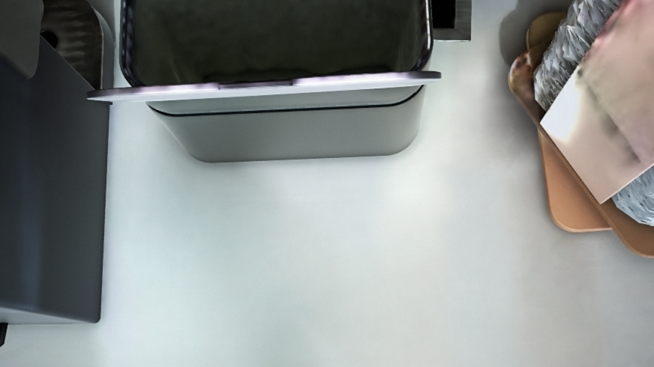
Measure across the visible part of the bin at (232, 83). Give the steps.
True size ≈ 24.4 cm
Edge pixels: (119, 63), (433, 46)
Size in the image = √((433 − 119)² + (63 − 46)²) = 314 px
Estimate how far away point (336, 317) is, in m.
0.835
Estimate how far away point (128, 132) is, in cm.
90.3
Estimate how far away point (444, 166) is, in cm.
85.9
